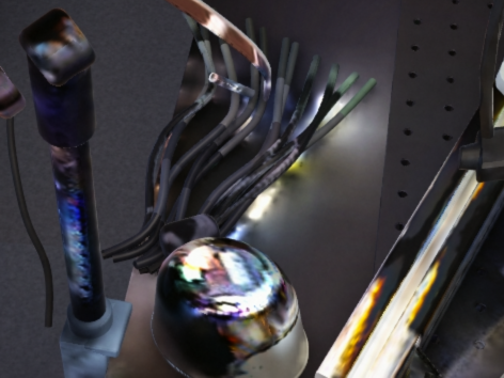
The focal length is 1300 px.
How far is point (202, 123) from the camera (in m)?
0.836
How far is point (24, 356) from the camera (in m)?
1.665
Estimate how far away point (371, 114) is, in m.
0.854
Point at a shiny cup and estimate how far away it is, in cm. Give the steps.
Location: (199, 316)
Edges: (153, 307), (298, 307)
Apparent span = 298 − 153 = 145 px
Real span ≈ 8.0 cm
Distance from the camera = focal length × real span / apparent span = 1300 × 8.0 / 145 = 71.7 cm
